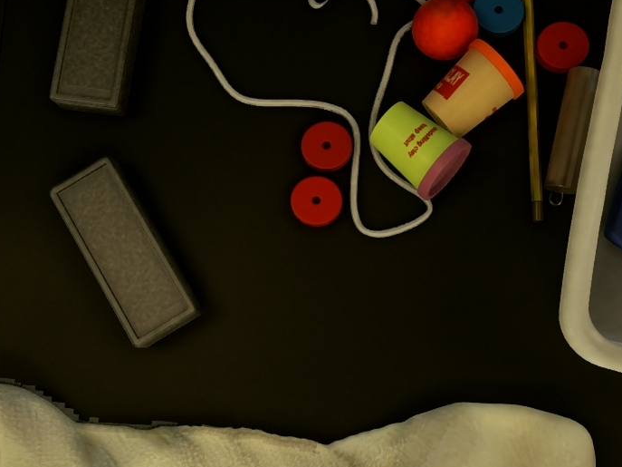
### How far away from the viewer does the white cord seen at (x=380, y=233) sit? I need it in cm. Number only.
60.6

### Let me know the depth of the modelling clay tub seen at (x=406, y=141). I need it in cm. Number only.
57.8

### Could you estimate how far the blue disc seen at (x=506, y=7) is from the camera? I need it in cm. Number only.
61.6

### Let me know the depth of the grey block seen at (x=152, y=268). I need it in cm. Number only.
58.8

